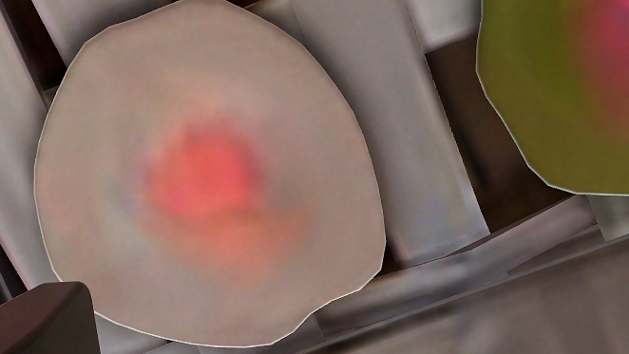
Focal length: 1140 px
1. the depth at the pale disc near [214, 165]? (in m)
It's 0.207 meters away.
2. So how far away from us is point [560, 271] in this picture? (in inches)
8.0 inches, roughly.
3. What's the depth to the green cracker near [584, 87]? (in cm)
It's about 19.5 centimeters away.
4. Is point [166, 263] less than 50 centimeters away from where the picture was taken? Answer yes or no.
yes
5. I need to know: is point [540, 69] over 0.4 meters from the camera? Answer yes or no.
no
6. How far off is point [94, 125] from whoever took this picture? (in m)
Roughly 0.206 meters.
